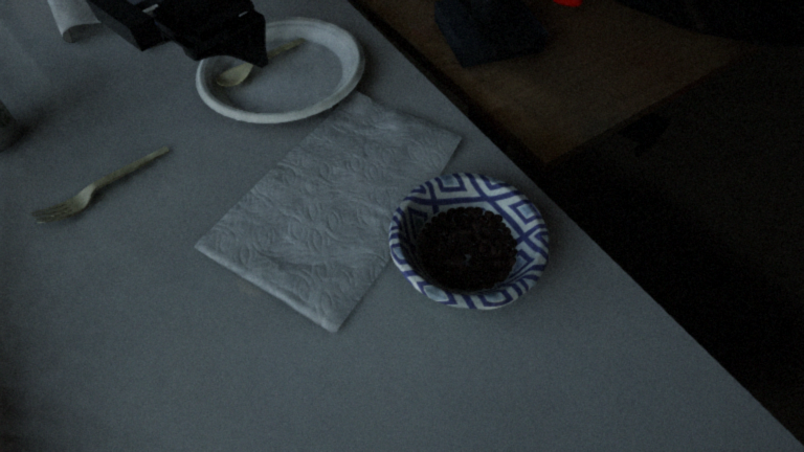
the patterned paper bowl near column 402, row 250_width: 14.9 centimeters.
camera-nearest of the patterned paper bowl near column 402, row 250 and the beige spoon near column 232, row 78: The patterned paper bowl.
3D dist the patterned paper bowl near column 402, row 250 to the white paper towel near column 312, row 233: 10.8 centimeters.
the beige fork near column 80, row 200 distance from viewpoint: 48.9 centimeters.
